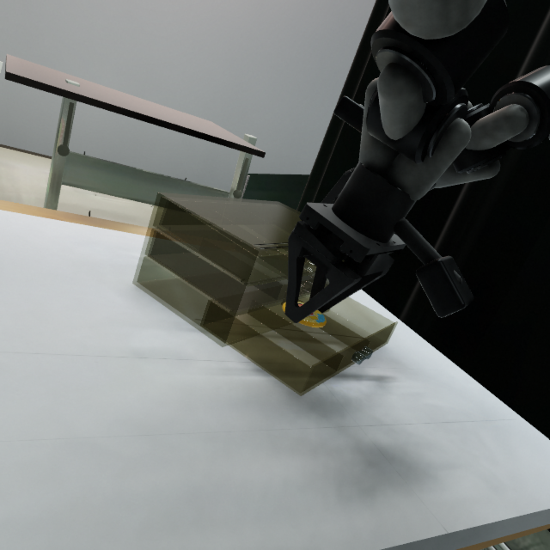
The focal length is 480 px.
Which is farther from the spot the photo was taken from, pixel (359, 89) or pixel (509, 124)?
A) pixel (509, 124)
B) pixel (359, 89)
Answer: B
Determine whether pixel (420, 268) is positioned farther from the camera than pixel (549, 391).
A) No
B) Yes
Answer: A
Which one is more distant from the lens: pixel (387, 198) or pixel (418, 299)?
A) pixel (387, 198)
B) pixel (418, 299)
Answer: B
Where along the depth axis is pixel (452, 133), counting from the camera?
A) 0.33 metres
B) 0.16 metres
C) 1.48 metres
D) 0.70 metres
Answer: A
